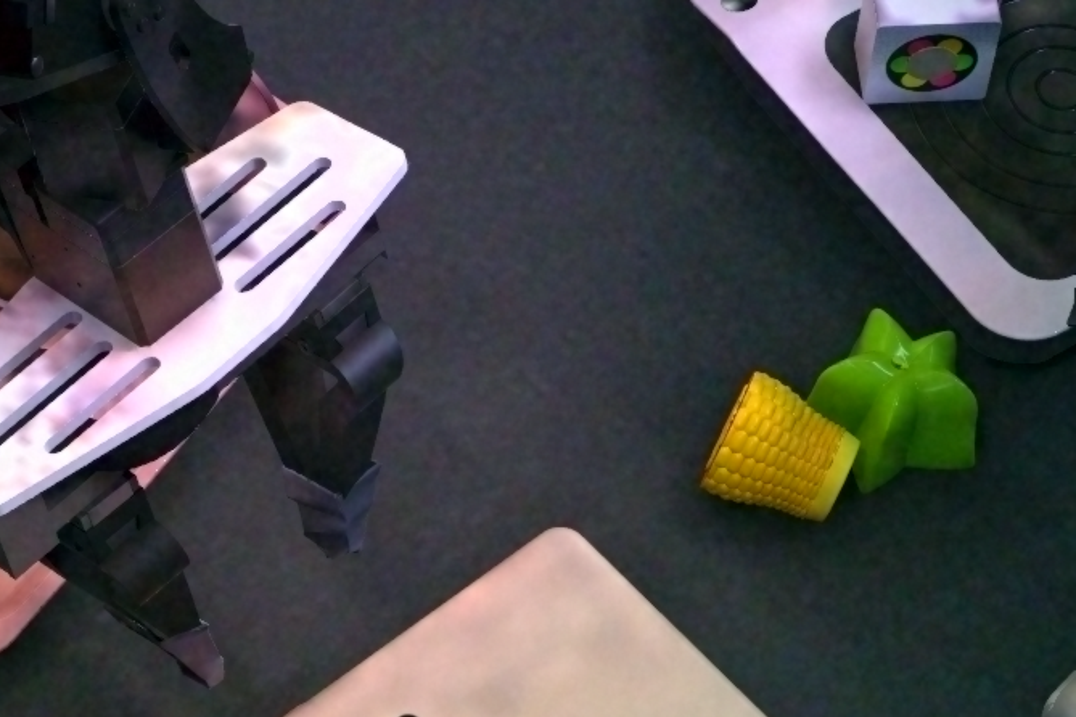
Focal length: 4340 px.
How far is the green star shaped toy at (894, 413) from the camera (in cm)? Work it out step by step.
True size ≈ 4.5 cm
Edge pixels: (865, 322), (912, 467)
Size in the image = √((912 − 865)² + (467 − 322)²) = 152 px
Depth = focal length × true size / size in the image = 4340 × 4.5 / 152 = 128.5 cm
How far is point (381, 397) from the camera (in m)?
1.15
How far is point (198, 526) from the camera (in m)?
1.28
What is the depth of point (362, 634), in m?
1.26
